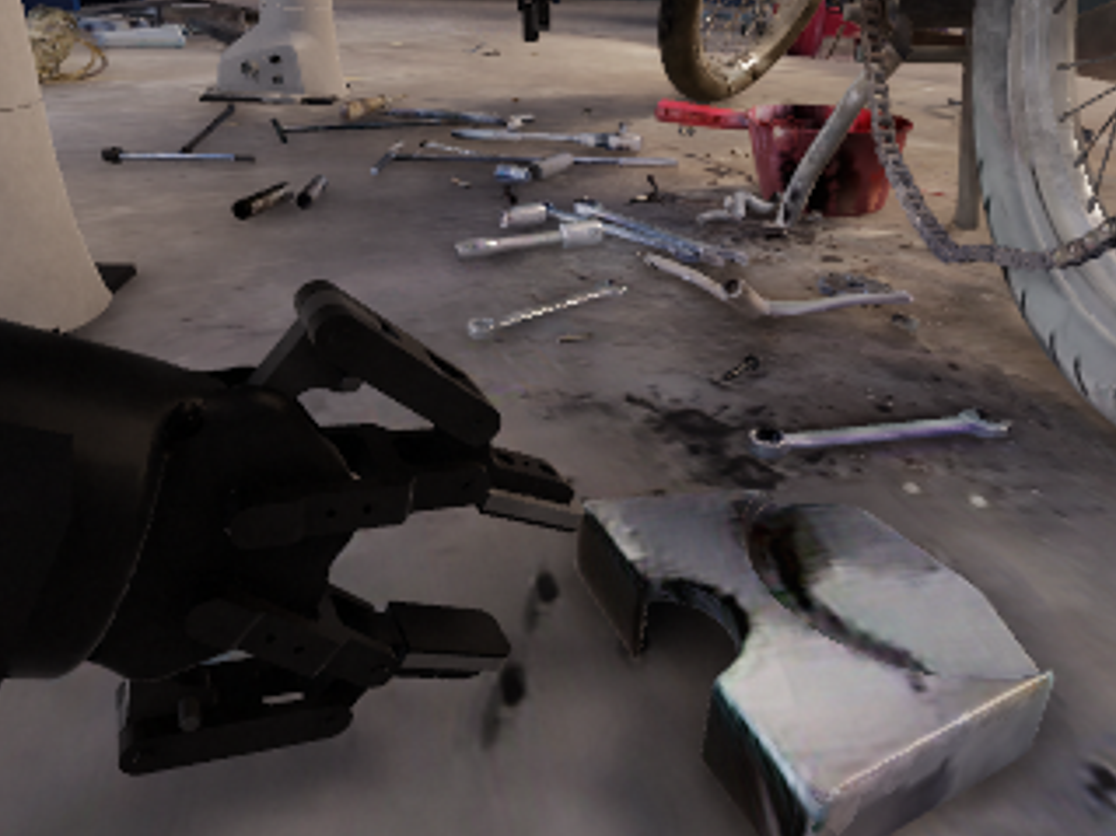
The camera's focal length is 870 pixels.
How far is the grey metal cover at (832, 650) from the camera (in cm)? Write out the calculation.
Physical size ≈ 13.6 cm
Edges: (725, 489), (937, 807)
Size in pixels = √((937 - 725)² + (807 - 489)²) = 382 px
Distance from the camera = focal length · physical size / size in pixels = 870 · 13.6 / 382 = 31.0 cm
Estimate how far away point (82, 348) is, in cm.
19.2
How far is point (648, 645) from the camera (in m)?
0.34
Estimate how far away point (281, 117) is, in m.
1.28
